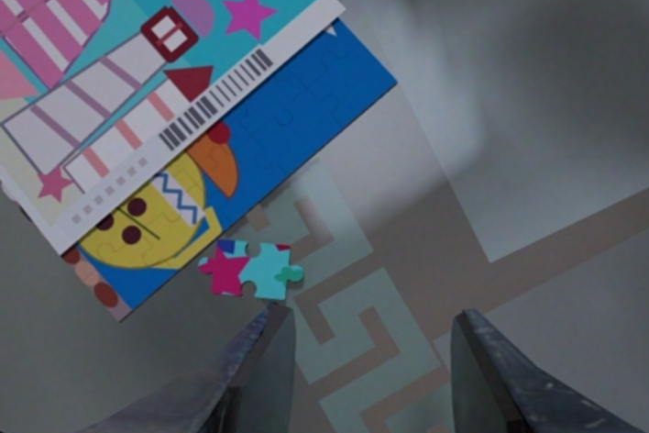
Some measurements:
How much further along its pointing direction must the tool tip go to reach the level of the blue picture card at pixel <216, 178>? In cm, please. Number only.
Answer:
5.7
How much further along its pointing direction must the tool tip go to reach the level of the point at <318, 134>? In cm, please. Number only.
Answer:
6.8
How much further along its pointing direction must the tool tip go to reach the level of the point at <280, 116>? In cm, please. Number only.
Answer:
7.3
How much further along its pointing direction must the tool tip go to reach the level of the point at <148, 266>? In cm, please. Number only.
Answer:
3.5
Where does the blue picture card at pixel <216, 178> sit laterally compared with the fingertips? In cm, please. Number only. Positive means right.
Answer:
-4.3
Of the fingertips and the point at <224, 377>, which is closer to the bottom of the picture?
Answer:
The point at <224, 377>.
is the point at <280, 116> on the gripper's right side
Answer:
No.
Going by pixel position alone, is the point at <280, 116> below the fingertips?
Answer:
No.
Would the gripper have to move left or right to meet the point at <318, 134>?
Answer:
left
